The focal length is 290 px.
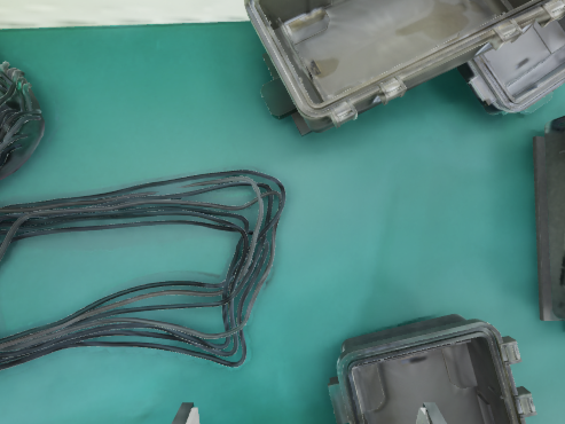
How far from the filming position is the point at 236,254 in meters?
0.200

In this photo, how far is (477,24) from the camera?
18.3cm

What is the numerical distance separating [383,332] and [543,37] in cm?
27.7

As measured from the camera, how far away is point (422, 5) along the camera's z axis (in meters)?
0.193

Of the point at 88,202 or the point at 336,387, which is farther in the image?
the point at 88,202

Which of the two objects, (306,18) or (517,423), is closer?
(517,423)

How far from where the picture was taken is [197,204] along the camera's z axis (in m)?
0.201

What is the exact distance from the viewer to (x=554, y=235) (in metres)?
0.216

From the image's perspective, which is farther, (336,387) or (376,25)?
(376,25)

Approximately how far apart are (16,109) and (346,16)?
0.218 metres

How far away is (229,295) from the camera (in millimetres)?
197

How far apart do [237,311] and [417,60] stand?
0.192 metres

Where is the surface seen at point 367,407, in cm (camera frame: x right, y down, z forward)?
(6.0, 13.5, 19.7)

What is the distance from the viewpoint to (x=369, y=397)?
7.76 inches

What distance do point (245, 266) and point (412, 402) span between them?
0.149m

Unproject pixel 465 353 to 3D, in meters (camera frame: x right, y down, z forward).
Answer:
(0.128, 0.098, 0.190)

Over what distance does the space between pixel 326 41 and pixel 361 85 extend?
0.065 metres

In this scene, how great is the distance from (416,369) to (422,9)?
253mm

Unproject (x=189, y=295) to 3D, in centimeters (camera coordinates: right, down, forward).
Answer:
(-6.0, 5.5, 19.6)

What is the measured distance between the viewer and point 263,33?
17.2 cm

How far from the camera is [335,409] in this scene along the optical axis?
0.174 meters
